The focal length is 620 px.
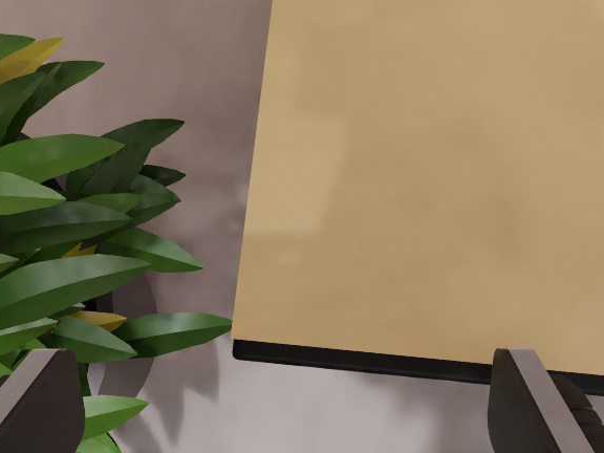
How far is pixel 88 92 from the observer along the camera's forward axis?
2.062ft

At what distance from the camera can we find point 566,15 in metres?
0.192

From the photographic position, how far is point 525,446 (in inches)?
4.09

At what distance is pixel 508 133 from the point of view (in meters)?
0.186

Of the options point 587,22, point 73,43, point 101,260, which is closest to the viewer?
point 587,22

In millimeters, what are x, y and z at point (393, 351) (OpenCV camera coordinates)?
(27, 36, 177)

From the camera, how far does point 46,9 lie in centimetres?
65.2

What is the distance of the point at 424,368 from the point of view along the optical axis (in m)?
0.176

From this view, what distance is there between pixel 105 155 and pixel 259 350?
172 mm

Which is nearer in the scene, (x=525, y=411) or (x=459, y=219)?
(x=525, y=411)

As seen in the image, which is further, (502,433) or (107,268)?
(107,268)

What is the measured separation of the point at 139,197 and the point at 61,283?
0.075 metres

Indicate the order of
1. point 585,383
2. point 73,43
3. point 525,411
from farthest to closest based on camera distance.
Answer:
point 73,43, point 585,383, point 525,411

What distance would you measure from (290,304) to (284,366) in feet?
1.265

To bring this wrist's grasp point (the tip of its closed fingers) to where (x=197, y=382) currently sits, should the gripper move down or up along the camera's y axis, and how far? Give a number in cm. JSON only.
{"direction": "down", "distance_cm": 10.9}

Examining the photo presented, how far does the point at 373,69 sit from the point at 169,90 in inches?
18.11

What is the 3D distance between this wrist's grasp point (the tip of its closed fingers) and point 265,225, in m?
0.064

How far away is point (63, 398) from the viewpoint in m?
0.122

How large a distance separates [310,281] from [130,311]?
11.80 inches

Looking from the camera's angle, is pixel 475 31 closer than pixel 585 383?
No

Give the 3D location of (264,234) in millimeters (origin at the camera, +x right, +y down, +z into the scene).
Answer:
(-11, 2, 188)

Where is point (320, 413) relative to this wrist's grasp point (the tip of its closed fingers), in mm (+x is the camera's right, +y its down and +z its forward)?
(19, 134, 409)

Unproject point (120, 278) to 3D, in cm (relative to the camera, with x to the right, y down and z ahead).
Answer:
(-8.4, 2.4, 29.0)

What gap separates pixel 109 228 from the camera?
1.053ft

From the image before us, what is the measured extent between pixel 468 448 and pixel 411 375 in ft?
1.292

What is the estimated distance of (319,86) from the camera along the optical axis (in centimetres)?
19.6

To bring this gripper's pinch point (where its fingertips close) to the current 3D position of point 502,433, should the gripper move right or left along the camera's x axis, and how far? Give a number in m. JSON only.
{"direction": "right", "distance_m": 0.042}
